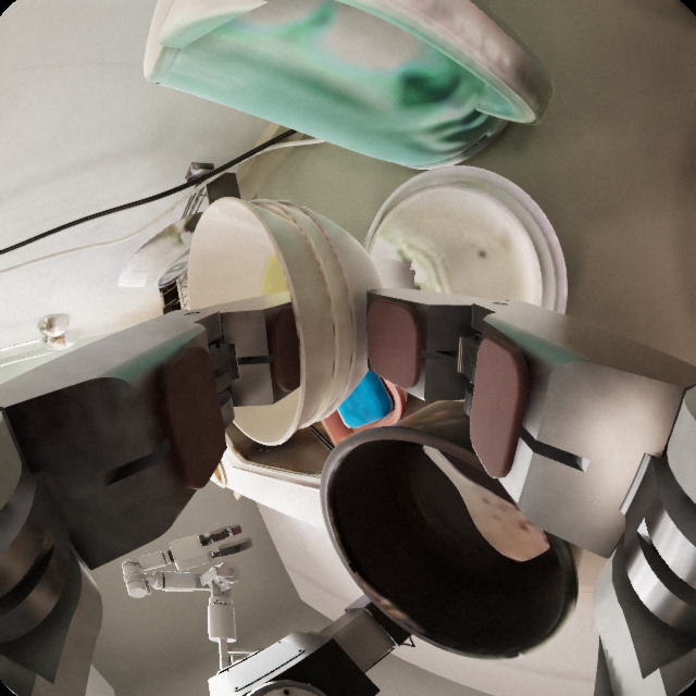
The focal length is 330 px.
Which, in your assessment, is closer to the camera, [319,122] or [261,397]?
[261,397]

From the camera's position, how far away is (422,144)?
198 mm

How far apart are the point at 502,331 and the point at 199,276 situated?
17.9 centimetres

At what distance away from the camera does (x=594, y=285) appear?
0.188 metres

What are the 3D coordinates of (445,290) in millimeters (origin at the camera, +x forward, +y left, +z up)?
(248, -76, 44)

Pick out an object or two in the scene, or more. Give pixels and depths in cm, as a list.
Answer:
- large black container [368,491]: 31.9 cm

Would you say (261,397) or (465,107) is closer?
(261,397)

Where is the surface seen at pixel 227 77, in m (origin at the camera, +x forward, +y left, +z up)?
(0.114, 0.058, 0.130)

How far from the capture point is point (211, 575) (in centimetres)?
89.3

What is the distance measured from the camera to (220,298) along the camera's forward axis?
0.659 feet

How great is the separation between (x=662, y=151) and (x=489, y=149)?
0.461 ft

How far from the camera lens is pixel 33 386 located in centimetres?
3.7

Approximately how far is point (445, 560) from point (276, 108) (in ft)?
1.415

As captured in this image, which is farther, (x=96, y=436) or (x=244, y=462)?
(x=244, y=462)

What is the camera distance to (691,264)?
12.9cm

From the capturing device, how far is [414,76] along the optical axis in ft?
0.443

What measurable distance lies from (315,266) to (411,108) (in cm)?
12.5

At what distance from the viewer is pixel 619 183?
154mm
